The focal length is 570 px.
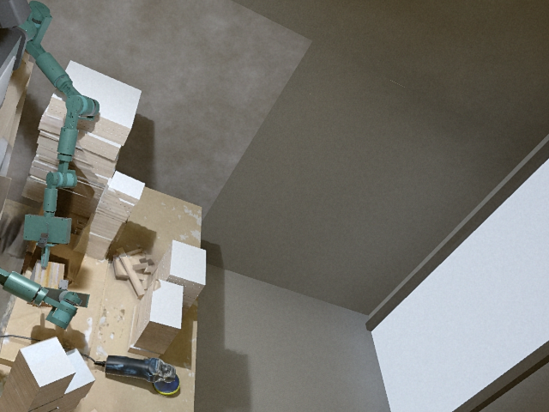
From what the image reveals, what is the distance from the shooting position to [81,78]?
2231mm

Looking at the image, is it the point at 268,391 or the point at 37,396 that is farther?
the point at 268,391

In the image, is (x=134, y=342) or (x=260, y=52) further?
(x=260, y=52)

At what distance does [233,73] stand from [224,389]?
1703 mm

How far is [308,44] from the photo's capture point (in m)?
2.807

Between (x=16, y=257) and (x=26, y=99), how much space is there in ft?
2.782

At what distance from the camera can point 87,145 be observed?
85.74 inches

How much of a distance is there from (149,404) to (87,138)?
39.94 inches

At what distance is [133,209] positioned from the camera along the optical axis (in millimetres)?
2643

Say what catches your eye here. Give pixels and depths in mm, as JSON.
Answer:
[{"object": "black power sander", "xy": [121, 364], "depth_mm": 1951}]

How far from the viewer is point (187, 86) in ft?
9.531

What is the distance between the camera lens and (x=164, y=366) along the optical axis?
6.593 ft

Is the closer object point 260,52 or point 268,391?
point 260,52

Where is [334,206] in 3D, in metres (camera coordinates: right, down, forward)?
(0.368, 0.003, 3.510)

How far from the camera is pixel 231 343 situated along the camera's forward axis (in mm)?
3370

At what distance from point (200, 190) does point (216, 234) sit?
37.0 centimetres

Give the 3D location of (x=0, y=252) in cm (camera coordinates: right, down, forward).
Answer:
(-147.7, 25.2, 300.5)

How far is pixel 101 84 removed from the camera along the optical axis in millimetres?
2274
